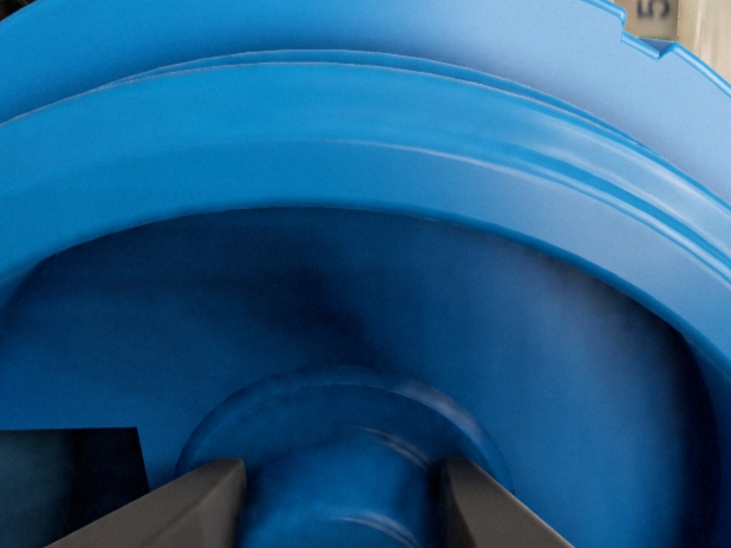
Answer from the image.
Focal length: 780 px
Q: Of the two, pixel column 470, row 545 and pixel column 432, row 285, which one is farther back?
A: Pixel column 432, row 285
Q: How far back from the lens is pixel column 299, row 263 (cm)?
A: 7.1 cm
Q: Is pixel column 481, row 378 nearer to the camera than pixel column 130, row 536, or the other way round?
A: Pixel column 130, row 536
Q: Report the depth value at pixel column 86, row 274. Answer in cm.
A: 7.2 cm
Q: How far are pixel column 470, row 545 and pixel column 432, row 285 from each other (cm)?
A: 2.7 cm
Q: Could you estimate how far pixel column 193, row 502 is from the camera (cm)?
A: 6.0 cm
